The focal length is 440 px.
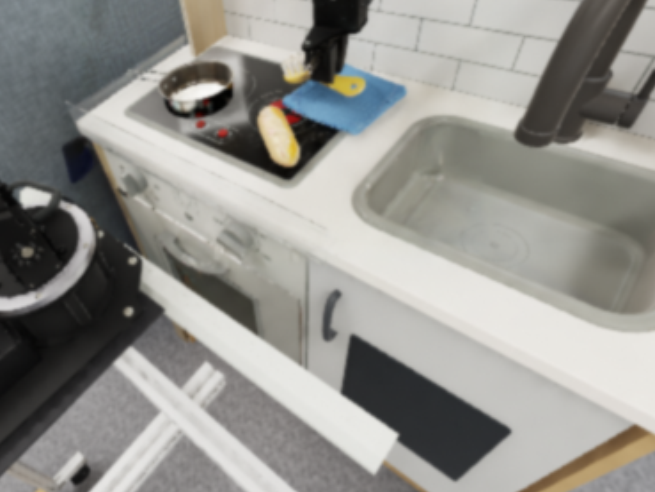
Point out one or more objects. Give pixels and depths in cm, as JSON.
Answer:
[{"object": "silver pot", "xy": [197, 93], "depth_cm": 56.3}, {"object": "bread", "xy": [268, 123], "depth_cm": 47.8}]

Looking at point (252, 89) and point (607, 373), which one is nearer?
point (607, 373)

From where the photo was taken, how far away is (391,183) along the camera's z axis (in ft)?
1.705

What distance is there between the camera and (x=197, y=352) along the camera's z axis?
3.326ft

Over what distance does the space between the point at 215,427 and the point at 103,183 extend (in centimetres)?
57.9

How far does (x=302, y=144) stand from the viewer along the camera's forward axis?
19.81 inches

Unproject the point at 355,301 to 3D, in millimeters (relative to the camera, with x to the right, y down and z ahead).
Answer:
(13, 53, 466)

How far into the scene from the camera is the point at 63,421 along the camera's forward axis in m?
0.874

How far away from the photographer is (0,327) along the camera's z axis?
28.1 cm

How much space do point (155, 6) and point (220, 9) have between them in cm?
12.6

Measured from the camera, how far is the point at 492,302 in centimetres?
39.7

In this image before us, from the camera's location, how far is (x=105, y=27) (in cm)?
59.4

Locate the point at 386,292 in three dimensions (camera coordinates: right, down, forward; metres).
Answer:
(0.036, 0.038, 0.414)

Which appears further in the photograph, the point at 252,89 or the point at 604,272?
the point at 252,89

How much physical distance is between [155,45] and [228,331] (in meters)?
0.576

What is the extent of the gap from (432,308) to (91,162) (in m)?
0.578

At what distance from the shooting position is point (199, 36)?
621 mm
